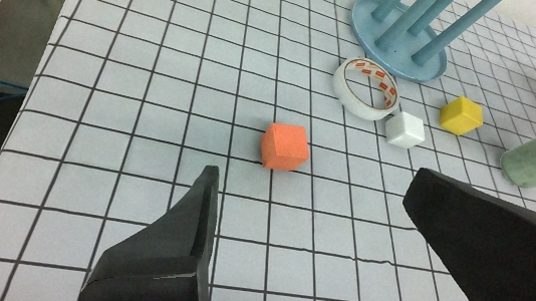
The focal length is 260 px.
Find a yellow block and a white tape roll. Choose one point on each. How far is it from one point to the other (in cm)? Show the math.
Yellow block: at (466, 110), depth ~ 35.3 cm
White tape roll: at (360, 107), depth ~ 32.7 cm
Difference across the image ~ 15.3 cm
Depth difference = 35.3 - 32.7 = 2.6 cm
Total distance = sqrt(difference across the image**2 + depth difference**2) = sqrt(15.3**2 + 2.6**2) = 15.5 cm
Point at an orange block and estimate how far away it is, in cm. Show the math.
Pixel: (282, 148)
Edges: (261, 146), (307, 146)
Apparent size = 307 - 261 = 46 px
True size ~ 4.7 cm
Depth = focal length * true size / apparent size = 260 * 4.7 / 46 = 26.6 cm
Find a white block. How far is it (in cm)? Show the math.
Pixel: (397, 129)
Edges: (403, 111), (406, 148)
Apparent size = sqrt((406 - 403)**2 + (148 - 111)**2) = 37 px
True size ~ 4.7 cm
Depth = focal length * true size / apparent size = 260 * 4.7 / 37 = 33.0 cm
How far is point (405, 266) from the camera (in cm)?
27.3
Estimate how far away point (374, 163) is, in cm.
31.8
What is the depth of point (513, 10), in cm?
59.3
